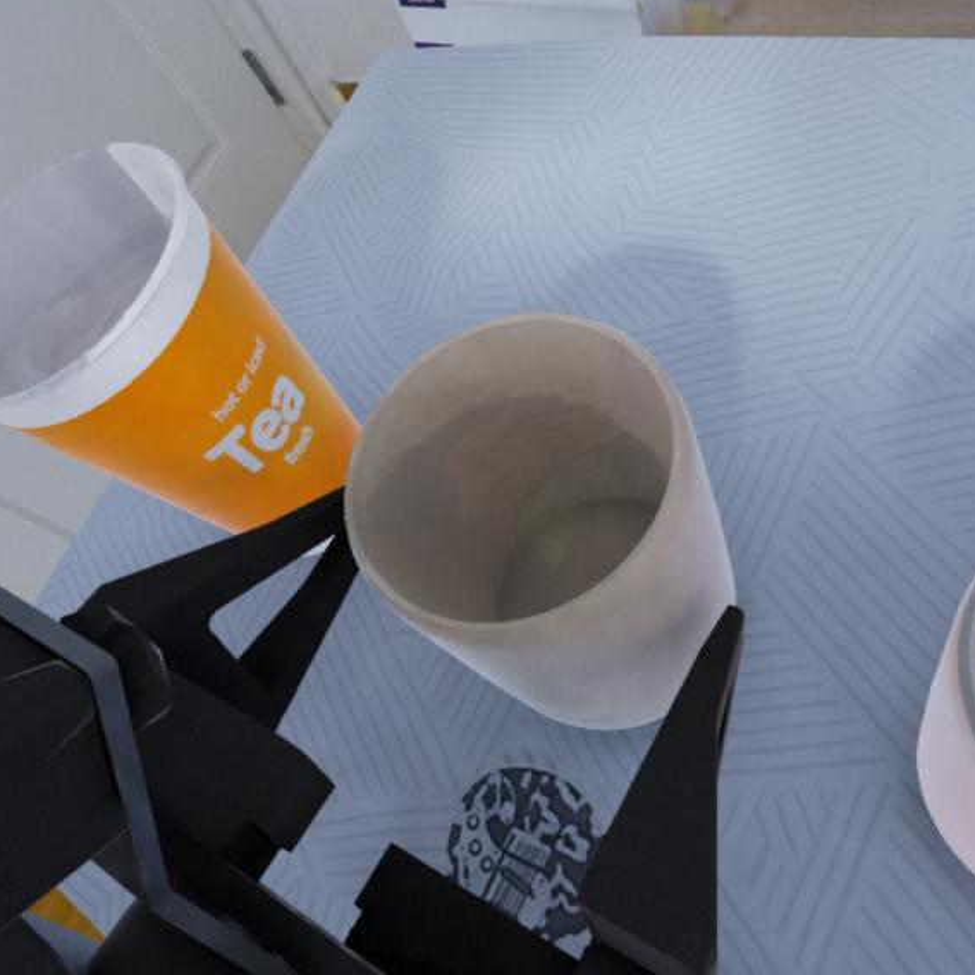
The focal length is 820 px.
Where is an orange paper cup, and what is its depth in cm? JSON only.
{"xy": [150, 301], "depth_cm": 19.4}
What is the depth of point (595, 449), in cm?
23.2
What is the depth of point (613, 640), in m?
0.163
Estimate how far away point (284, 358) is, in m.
0.249
